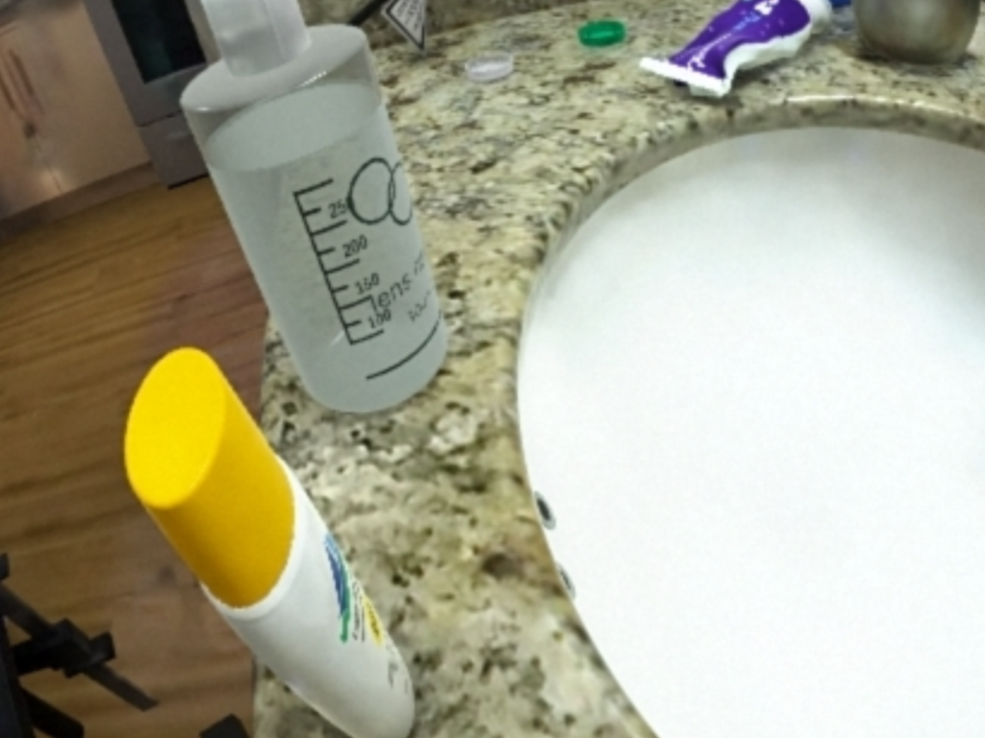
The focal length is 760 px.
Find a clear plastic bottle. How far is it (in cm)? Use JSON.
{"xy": [303, 118], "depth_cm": 19.2}
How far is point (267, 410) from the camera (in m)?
0.28
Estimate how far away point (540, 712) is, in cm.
18.4
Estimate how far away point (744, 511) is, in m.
0.34
